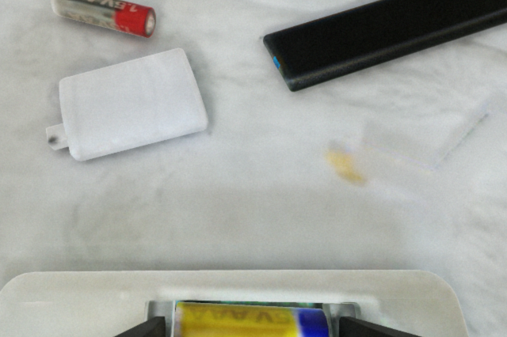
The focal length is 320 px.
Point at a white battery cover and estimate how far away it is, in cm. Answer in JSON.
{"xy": [103, 126], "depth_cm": 13.0}
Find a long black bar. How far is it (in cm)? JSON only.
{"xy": [401, 16], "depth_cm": 15.6}
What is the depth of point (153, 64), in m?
0.142
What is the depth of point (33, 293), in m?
0.094
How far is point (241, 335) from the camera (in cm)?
9.0
